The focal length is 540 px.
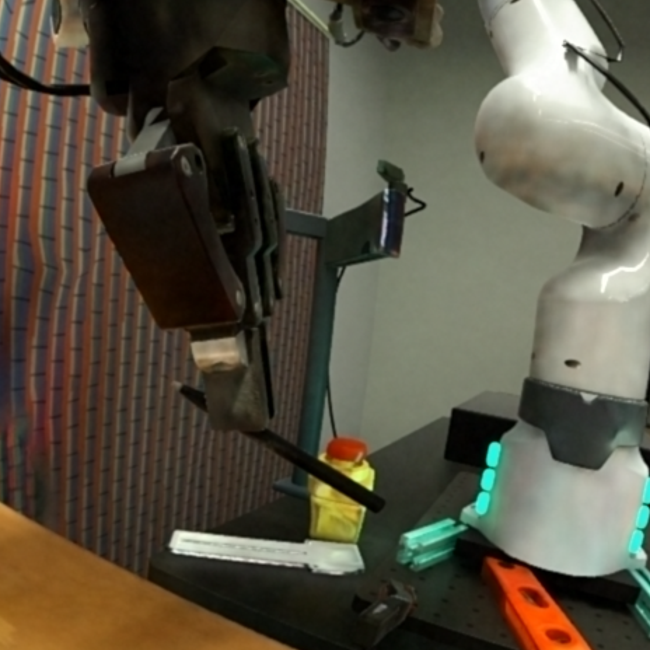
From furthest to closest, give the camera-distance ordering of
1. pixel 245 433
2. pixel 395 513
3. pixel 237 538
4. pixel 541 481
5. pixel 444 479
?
pixel 444 479 > pixel 395 513 > pixel 237 538 > pixel 541 481 > pixel 245 433

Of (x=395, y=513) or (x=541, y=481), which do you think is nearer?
(x=541, y=481)

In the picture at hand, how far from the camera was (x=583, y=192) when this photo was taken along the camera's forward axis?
15.59 inches

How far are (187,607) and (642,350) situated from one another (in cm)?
38.8

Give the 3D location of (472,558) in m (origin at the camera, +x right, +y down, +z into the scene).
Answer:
(0.134, 0.189, 0.426)

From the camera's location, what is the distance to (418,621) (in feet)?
1.111

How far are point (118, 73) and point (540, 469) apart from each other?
0.402 metres

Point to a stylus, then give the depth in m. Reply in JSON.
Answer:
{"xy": [290, 448], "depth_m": 0.201}

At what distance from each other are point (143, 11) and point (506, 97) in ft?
1.050

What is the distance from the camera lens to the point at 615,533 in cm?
39.1

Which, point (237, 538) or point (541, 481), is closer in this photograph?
point (541, 481)

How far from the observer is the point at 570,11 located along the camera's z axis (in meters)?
0.455

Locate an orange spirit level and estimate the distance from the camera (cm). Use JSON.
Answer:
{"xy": [530, 603], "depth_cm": 35.2}

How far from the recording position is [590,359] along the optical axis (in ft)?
1.311

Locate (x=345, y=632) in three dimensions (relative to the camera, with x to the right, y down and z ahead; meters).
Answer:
(0.023, 0.204, 0.328)

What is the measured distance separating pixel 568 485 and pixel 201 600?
0.984ft

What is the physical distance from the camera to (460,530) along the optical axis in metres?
0.451

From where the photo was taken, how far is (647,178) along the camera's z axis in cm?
39.7

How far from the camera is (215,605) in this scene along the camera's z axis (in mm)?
353

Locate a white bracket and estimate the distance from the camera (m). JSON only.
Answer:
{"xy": [299, 554], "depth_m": 0.437}
